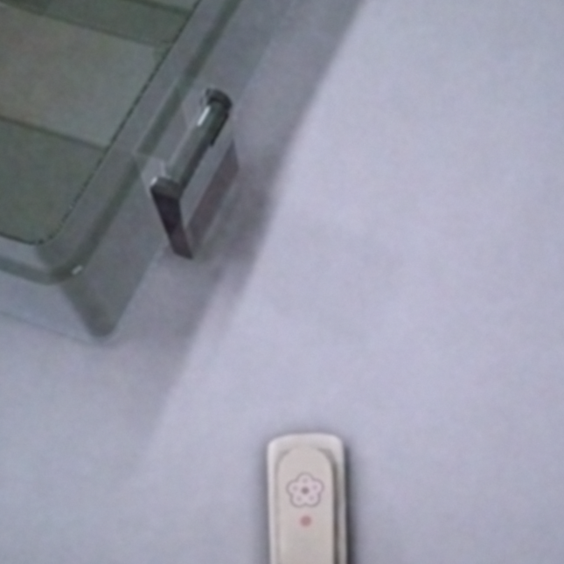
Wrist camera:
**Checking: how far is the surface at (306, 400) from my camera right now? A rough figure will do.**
Roughly 16 centimeters.

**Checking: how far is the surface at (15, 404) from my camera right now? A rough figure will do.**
Roughly 17 centimeters.

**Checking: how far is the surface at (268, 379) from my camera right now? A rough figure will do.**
Roughly 17 centimeters.

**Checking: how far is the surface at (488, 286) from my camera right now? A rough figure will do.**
Roughly 17 centimeters.

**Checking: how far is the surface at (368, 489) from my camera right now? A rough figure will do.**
Roughly 15 centimeters.

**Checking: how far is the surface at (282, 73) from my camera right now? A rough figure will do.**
Roughly 21 centimeters.

